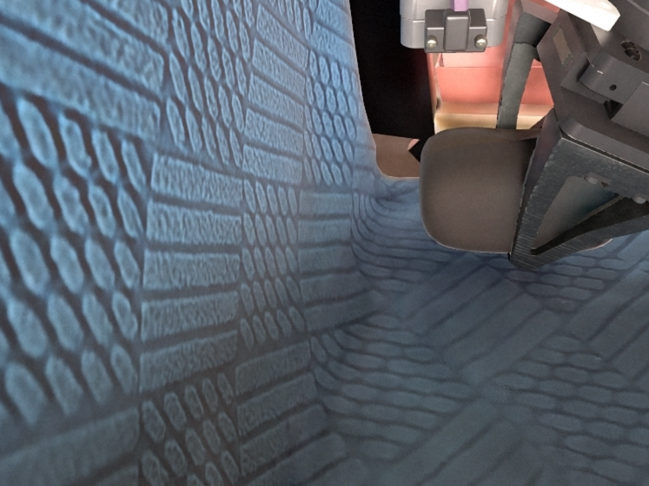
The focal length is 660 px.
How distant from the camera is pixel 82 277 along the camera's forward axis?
0.136 metres

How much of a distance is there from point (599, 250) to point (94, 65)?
10.79 inches

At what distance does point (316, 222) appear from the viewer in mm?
303

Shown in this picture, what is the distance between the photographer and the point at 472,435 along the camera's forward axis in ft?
0.845

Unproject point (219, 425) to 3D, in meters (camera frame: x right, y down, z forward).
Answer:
(-0.032, 0.056, 0.200)

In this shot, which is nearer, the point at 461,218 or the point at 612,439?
the point at 612,439

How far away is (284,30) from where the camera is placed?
260 mm

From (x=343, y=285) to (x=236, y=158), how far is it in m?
0.114

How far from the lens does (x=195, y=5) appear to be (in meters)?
0.185

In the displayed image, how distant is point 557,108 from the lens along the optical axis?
0.237 metres

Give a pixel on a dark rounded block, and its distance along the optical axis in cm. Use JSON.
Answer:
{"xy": [458, 200], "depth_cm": 28.7}

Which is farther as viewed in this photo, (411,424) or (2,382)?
(411,424)

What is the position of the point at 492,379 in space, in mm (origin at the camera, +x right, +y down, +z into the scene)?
(70, 57, 276)

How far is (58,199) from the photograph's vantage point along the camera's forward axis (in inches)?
5.07

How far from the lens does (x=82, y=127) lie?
0.136 m

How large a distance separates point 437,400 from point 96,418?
0.542ft

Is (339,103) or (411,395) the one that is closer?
(411,395)

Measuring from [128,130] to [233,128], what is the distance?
0.067 meters
